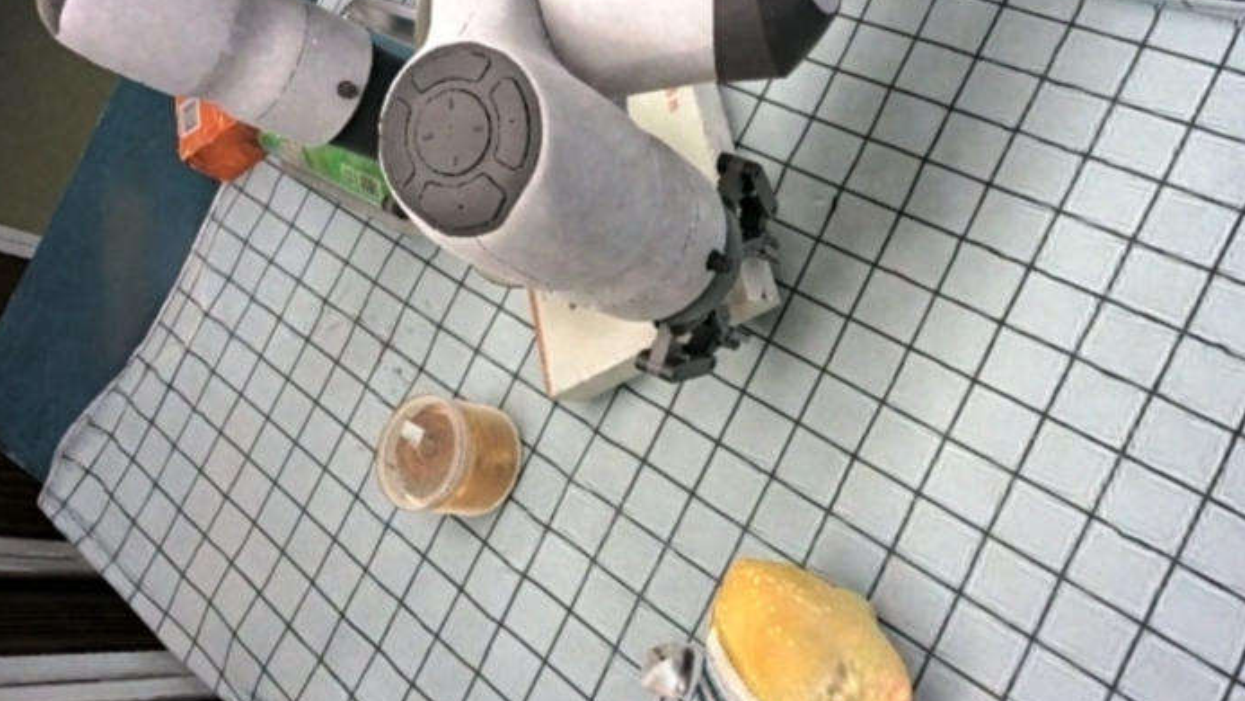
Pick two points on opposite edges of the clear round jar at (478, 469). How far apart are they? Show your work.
True size ≈ 7.9 cm
Endpoints: (470, 515), (491, 406)
Apparent size = √((491 − 470)² + (515 − 406)²) = 111 px
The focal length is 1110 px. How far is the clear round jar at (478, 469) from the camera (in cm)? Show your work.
Depth = focal length × true size ÷ apparent size = 1110 × 7.9 ÷ 111 = 79.0 cm
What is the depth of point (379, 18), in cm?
103.1
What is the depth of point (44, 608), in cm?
123.5
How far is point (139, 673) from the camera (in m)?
0.94
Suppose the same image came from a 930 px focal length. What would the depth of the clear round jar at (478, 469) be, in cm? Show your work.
Depth = focal length × true size ÷ apparent size = 930 × 7.9 ÷ 111 = 66.2 cm
